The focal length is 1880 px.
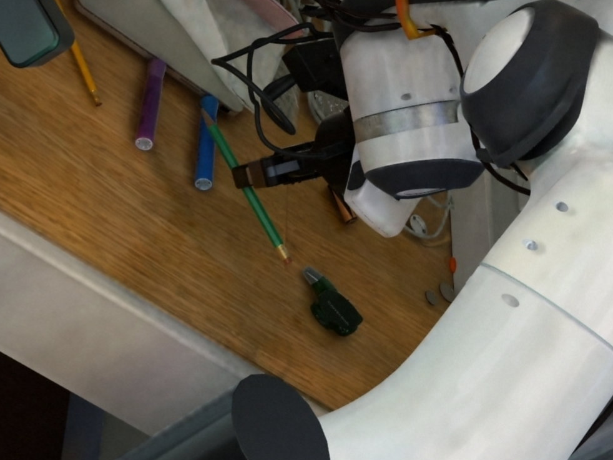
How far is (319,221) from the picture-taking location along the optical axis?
1.980 metres

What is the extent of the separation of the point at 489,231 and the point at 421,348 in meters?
1.015

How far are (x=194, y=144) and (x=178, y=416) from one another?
27.4cm

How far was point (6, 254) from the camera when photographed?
5.393ft

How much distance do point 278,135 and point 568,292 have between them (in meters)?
0.953

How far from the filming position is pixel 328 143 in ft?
5.631

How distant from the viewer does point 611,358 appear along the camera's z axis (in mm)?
1088

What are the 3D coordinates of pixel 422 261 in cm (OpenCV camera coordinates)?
(12.9, 3.5, 209.3)

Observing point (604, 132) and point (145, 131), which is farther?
point (145, 131)

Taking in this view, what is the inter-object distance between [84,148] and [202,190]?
0.498 ft

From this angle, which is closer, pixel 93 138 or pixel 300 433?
pixel 300 433

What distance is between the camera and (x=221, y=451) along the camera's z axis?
42.4 cm

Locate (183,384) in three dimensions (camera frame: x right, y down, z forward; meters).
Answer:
(-0.116, 0.147, 1.779)

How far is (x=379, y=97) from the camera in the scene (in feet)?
5.090

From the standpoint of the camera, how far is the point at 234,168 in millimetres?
1828

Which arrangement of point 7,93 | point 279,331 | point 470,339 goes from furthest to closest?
point 279,331
point 7,93
point 470,339

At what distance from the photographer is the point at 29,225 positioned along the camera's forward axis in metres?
1.642
